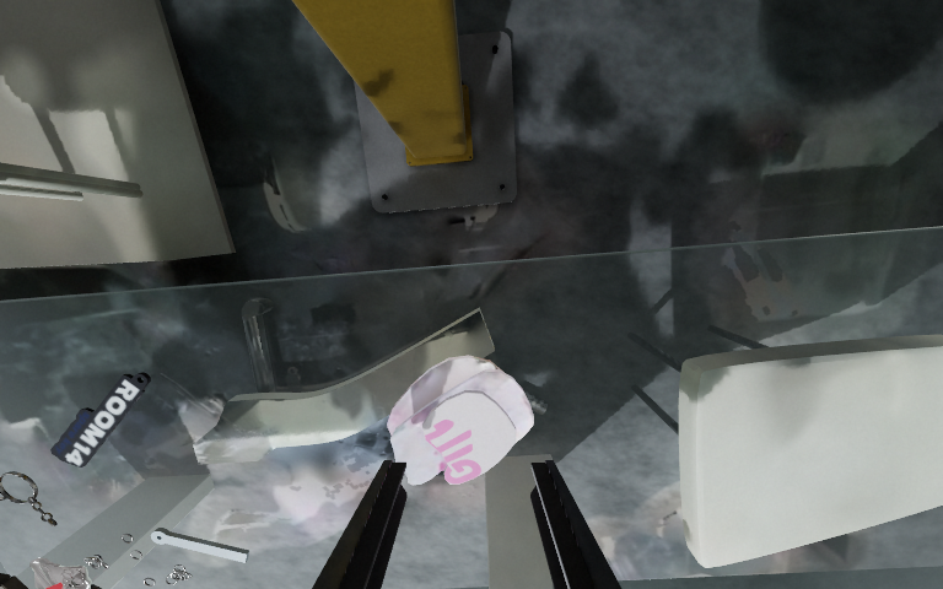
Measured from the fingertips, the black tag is 0.251 m away.
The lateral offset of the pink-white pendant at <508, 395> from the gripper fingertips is 0.023 m right.
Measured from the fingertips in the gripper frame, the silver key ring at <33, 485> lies 0.291 m left, 0.032 m down and 0.029 m forward.
